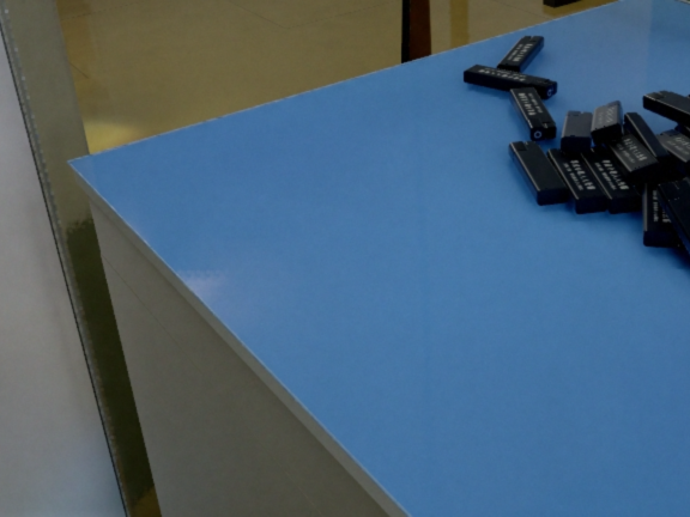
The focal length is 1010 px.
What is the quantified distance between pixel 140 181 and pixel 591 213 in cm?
31.3

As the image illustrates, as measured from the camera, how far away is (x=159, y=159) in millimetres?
749

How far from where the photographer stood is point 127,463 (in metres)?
1.377

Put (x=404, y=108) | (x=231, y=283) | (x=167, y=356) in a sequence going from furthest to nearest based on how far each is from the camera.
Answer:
(x=404, y=108) → (x=167, y=356) → (x=231, y=283)

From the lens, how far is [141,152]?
0.763 meters

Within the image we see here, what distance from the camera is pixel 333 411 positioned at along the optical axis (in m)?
0.481

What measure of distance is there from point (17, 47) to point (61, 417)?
0.483m

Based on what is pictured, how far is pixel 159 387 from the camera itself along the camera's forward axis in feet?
2.524

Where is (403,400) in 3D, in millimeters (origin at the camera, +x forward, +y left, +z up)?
(484, -28, -68)

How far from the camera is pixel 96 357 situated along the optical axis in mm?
1282

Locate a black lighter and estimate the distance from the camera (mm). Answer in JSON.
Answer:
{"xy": [627, 156], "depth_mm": 649}

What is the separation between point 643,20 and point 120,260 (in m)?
0.531

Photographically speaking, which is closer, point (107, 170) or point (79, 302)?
point (107, 170)

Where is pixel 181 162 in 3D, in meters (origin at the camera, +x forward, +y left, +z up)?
(0.742, 0.120, 0.071)

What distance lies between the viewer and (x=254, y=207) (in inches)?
26.39

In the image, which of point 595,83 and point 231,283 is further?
point 595,83

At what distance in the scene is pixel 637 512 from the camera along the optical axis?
409 millimetres

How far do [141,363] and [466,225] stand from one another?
308mm
